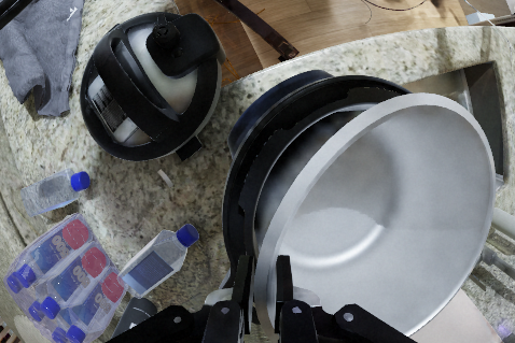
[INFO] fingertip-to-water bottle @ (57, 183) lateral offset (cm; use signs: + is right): -33.6
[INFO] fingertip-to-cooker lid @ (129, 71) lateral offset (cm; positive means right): -16.8
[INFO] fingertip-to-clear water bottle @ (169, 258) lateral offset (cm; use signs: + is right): -14.3
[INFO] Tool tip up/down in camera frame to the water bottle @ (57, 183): up
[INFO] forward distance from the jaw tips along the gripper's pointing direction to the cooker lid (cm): 15.4
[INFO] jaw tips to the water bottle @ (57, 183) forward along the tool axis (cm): 15.1
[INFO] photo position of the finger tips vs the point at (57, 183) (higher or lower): lower
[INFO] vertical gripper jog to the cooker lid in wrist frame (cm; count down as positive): -15.5
